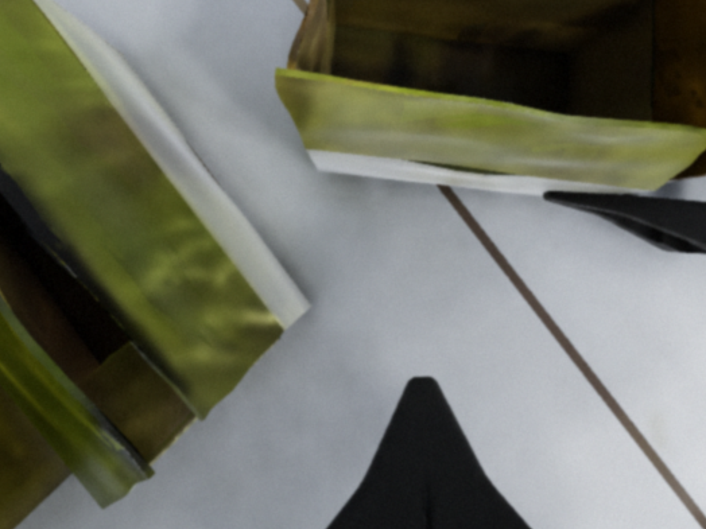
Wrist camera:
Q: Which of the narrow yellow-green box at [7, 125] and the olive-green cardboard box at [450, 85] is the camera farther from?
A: The olive-green cardboard box.
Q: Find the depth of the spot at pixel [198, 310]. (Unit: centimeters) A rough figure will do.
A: 20 cm.
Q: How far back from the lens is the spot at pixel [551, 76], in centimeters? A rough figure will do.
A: 29 cm.
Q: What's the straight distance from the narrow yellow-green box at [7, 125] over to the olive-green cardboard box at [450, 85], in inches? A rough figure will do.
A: 8 in.
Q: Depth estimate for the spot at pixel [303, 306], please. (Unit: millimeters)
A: 277 mm.
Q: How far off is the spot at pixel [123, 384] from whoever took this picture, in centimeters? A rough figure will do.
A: 22 cm.
